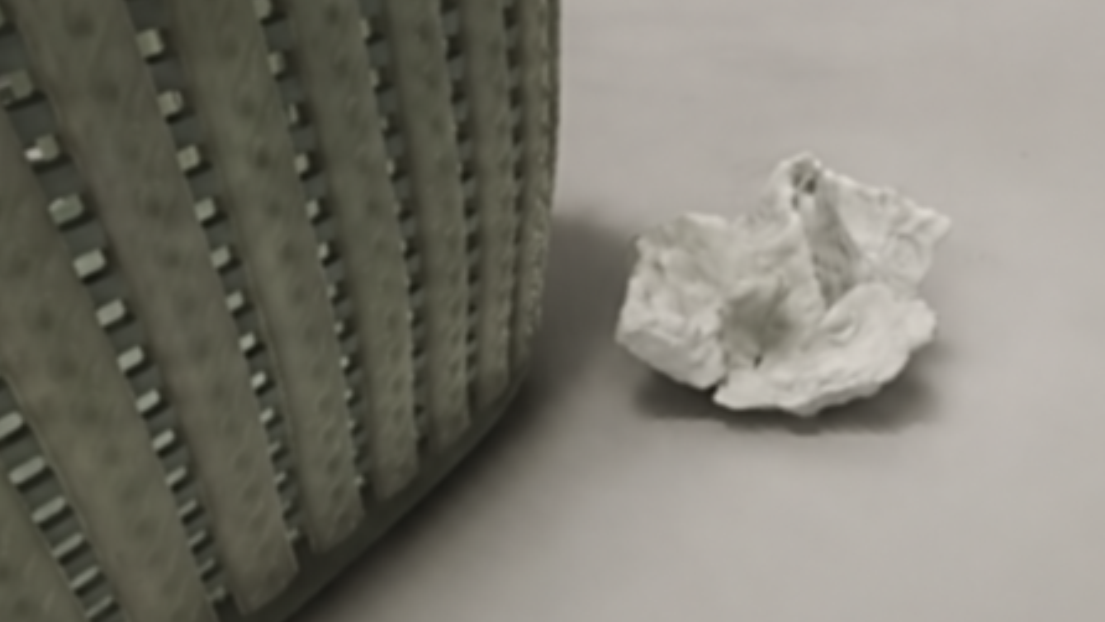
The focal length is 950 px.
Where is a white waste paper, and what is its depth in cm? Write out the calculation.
Position in the image: (826, 229)
Endpoints: (626, 259), (921, 301)
Apparent span = √((921 - 626)² + (301 - 259)²) = 298 px
Real span ≈ 4.7 cm
Distance from the camera = focal length × real span / apparent span = 950 × 4.7 / 298 = 15.0 cm
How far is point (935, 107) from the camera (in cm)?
24.5
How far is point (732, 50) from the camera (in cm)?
29.5
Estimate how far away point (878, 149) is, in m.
0.226
